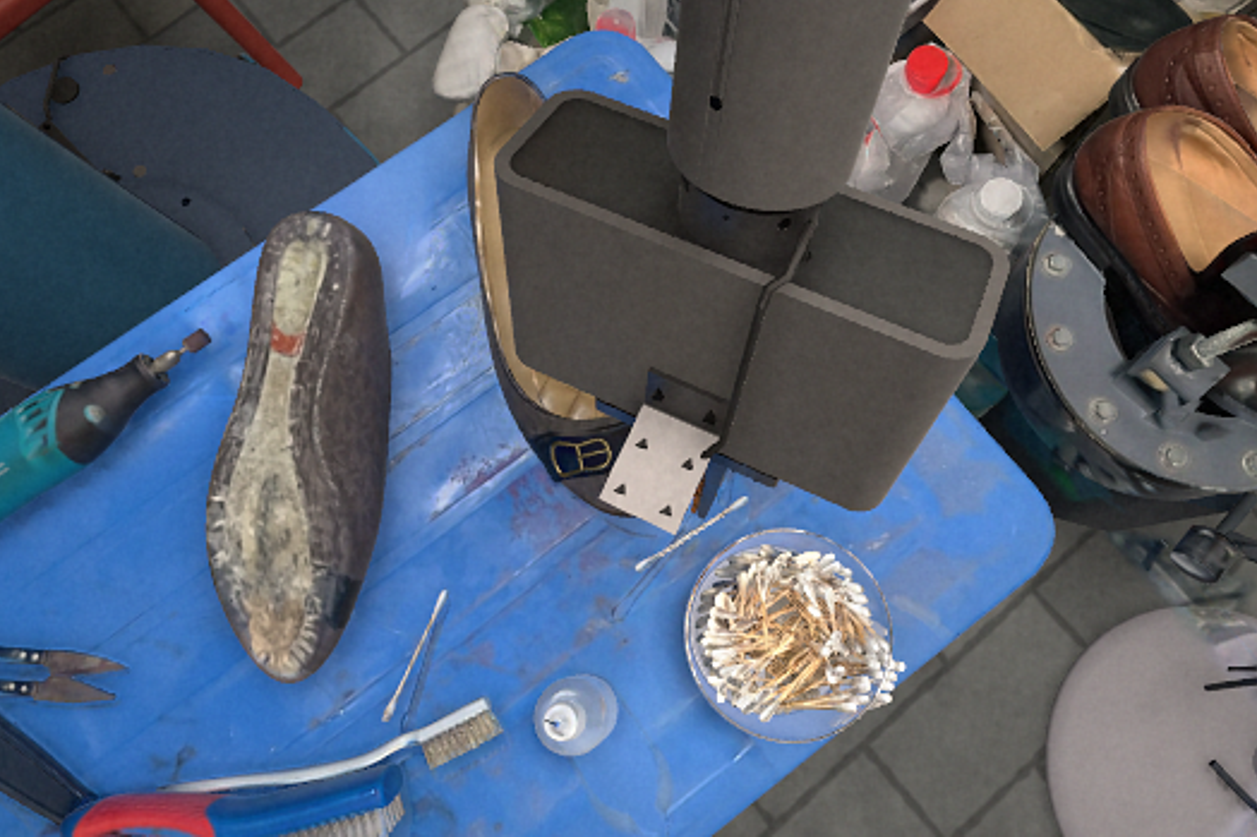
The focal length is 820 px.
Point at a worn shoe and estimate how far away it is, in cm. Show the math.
Pixel: (332, 435)
Opposite edges: (261, 670), (350, 223)
Size in pixels = sqrt((350 - 261)^2 + (670 - 223)^2) = 456 px
True size ≈ 22.9 cm
Depth = focal length * true size / size in pixels = 820 * 22.9 / 456 = 41.2 cm
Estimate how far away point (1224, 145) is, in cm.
54.9
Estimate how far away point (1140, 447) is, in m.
0.56
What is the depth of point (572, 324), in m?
0.25
